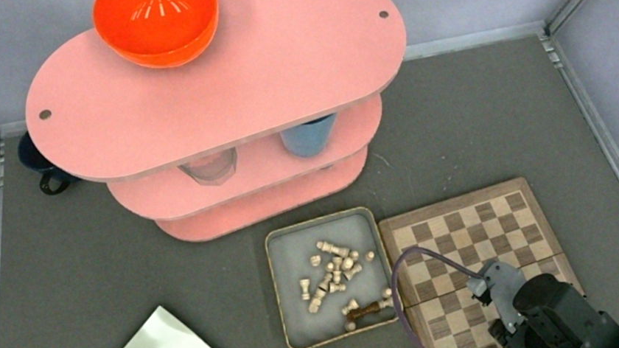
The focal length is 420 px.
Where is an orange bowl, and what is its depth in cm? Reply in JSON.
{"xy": [164, 9], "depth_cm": 44.0}
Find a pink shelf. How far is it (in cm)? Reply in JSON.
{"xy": [327, 41], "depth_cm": 45.7}
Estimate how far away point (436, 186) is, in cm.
78.1
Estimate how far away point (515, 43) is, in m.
0.926
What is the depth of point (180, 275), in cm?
69.1
